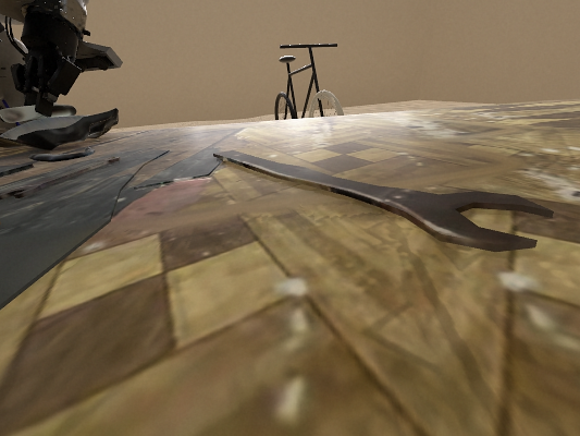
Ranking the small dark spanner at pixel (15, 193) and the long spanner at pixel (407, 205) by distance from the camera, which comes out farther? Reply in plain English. My answer is the small dark spanner.
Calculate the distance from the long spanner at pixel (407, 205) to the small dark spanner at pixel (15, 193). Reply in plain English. approx 0.316 m
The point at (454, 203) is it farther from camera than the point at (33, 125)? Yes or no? No
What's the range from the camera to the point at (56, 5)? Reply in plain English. About 0.511 m.
